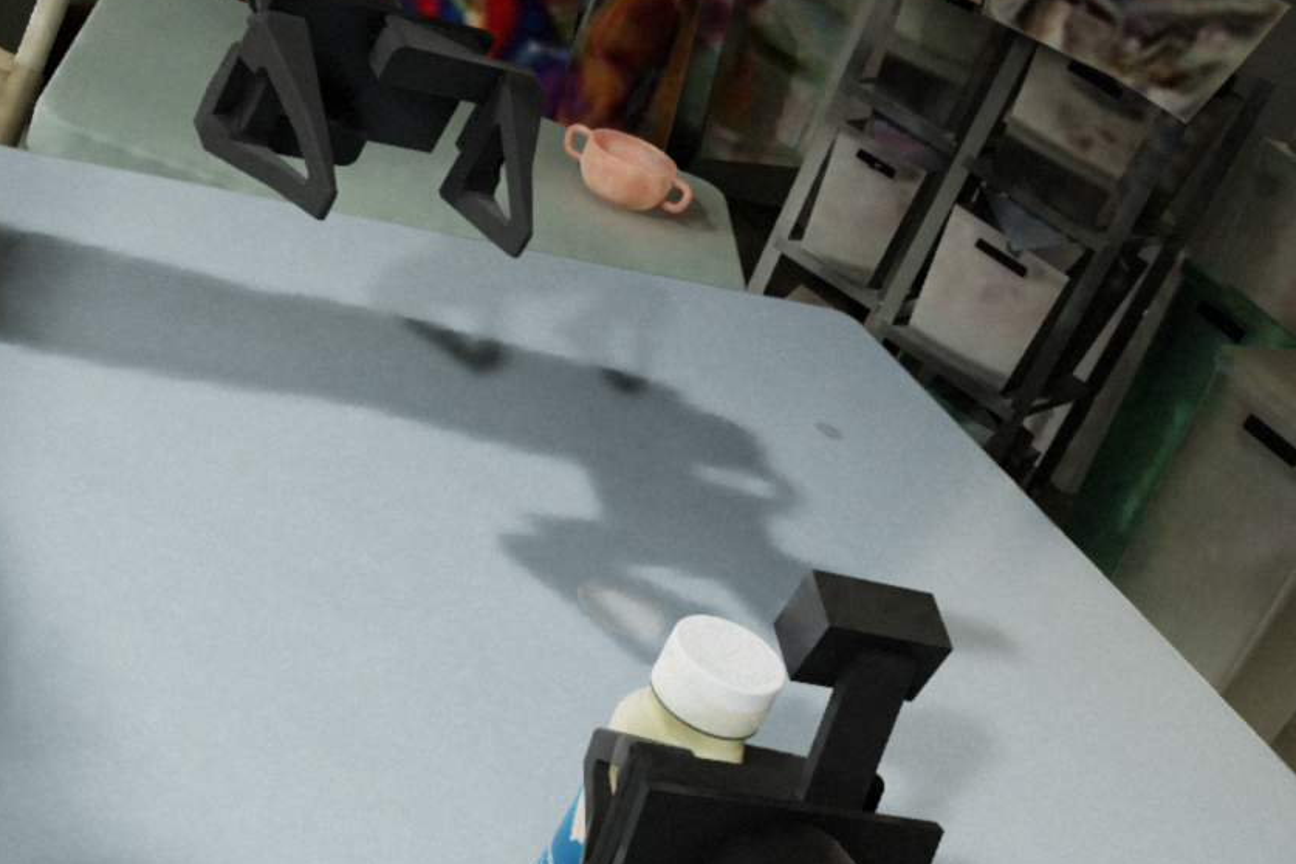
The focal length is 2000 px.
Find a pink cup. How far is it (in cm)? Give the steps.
Location: (620, 178)
Edges: (563, 146), (691, 197)
Apparent span = √((691 − 563)² + (197 − 146)²) = 138 px
True span ≈ 15.9 cm
Depth = focal length × true span / apparent span = 2000 × 15.9 / 138 = 230.4 cm
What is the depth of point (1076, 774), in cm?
102.4
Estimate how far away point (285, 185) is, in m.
0.781
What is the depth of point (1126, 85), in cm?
245.4
